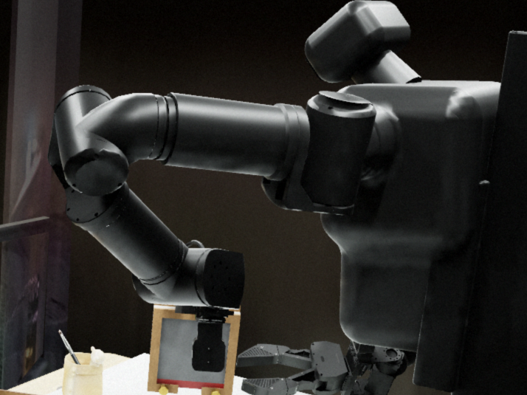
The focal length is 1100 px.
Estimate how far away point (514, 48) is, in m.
1.39
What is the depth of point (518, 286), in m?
1.45
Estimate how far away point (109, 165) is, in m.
1.26
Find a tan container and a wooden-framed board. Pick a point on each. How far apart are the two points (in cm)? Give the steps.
Tan container: at (85, 391), depth ~ 193.3 cm
Wooden-framed board: at (153, 387), depth ~ 185.9 cm
Offset across the image ~ 11.9 cm
Depth offset = 193.3 - 185.9 = 7.4 cm
Total distance = sqrt(offset across the image**2 + depth offset**2) = sqrt(11.9**2 + 7.4**2) = 14.0 cm
